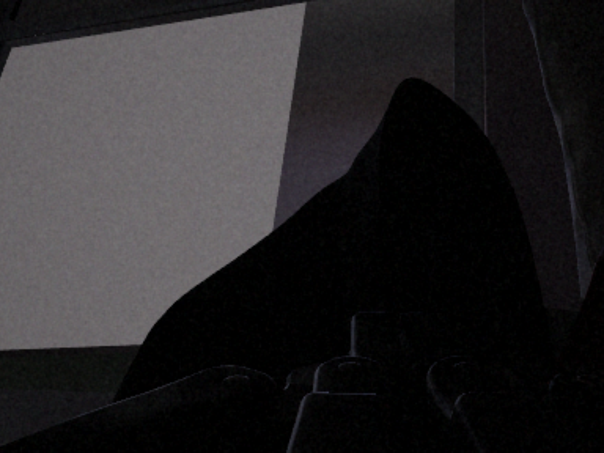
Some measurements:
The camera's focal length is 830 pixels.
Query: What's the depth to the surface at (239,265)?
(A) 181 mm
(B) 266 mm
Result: B
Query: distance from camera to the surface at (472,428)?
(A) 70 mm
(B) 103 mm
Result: B
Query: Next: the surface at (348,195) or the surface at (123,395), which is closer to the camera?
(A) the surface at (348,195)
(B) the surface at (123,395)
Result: A
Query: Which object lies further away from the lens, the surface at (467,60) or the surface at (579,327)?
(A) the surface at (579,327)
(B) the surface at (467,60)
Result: B
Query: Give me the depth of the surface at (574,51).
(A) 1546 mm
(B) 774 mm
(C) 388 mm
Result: B
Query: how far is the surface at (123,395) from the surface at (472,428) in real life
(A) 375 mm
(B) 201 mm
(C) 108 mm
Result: B
